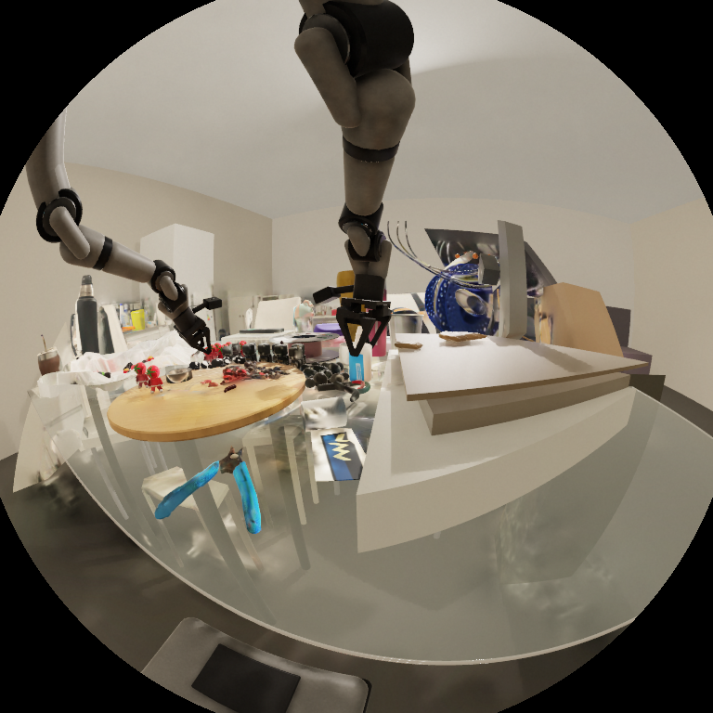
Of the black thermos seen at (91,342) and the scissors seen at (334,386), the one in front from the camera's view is the scissors.
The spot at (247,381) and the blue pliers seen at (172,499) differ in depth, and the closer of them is the blue pliers seen at (172,499).
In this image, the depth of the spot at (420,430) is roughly 197 millimeters.
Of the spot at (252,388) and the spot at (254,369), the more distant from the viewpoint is the spot at (254,369).
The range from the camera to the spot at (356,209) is 332 millimeters.
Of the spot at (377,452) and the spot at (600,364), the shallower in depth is the spot at (377,452).
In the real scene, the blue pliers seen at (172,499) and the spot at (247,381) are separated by 321 millimeters, point to point.
